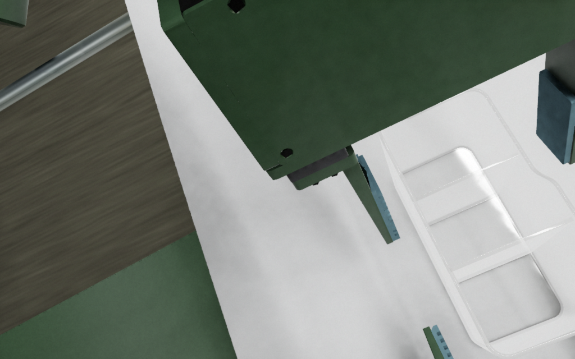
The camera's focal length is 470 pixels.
- Is pixel 339,163 less than 30 cm from the camera? True or false?
- True.
- Is pixel 477,78 less than 7 cm from the camera? True or false?
- False.
- Is pixel 473,23 less than 8 cm from the camera? True or false?
- False.
- Is pixel 221,159 less than 70 cm from the camera? True or false?
- True.
- Is pixel 294,271 less than 60 cm from the camera? True or false?
- True.
